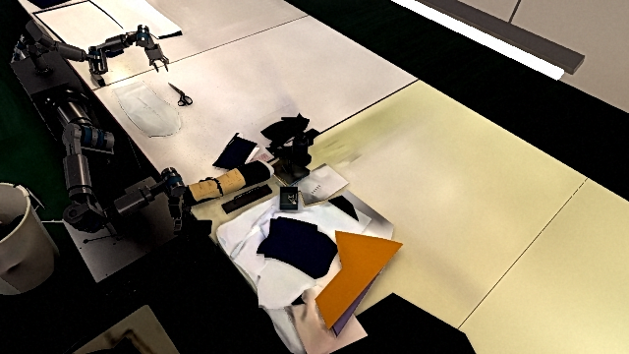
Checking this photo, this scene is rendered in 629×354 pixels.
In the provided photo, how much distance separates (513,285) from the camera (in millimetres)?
1661

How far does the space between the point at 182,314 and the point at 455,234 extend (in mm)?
1666

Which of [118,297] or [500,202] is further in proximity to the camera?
[118,297]

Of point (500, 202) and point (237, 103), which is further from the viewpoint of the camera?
point (237, 103)

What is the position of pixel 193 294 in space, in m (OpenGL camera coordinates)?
(-0.771, -0.746, -2.403)

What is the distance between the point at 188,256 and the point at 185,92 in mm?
1040

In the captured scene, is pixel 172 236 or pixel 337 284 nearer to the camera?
pixel 337 284

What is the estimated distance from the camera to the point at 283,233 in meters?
1.741

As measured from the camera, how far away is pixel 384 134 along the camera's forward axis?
2283 mm

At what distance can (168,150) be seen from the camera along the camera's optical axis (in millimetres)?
2077

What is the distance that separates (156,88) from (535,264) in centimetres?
236.6

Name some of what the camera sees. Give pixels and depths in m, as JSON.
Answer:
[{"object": "ochre sheet", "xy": [360, 251], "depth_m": 1.672}, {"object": "long dark weight", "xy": [249, 199], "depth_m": 1.867}]

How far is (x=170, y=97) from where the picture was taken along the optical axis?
2.389 m

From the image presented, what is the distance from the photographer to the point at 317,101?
2457 millimetres

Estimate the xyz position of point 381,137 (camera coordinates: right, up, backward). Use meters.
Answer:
(0.403, 0.238, -2.264)

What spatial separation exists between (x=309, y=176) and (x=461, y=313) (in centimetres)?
95.9

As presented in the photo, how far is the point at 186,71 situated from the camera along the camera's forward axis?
259.3 cm

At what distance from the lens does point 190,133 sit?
85.92 inches
